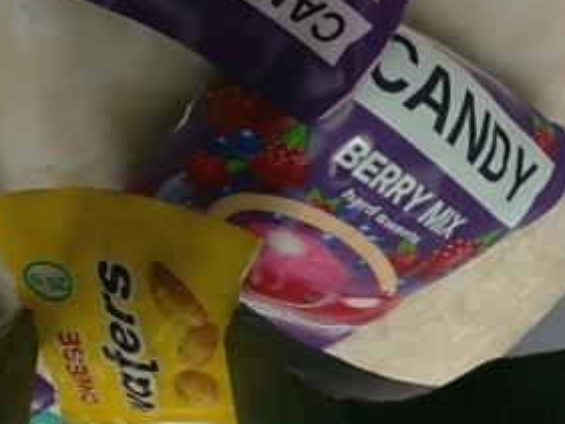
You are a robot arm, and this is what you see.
the spot at pixel (401, 328) depth (from camera): 10.0 inches
the yellow snack bag seen at (119, 260) depth (from camera): 4.5 inches
the spot at pixel (407, 157) depth (from camera): 5.1 inches
the spot at pixel (483, 101) depth (from camera): 5.3 inches
the spot at pixel (354, 222) depth (from camera): 5.6 inches
the spot at pixel (421, 149) depth (from camera): 5.0 inches
the spot at pixel (222, 45) observed depth: 4.0 inches
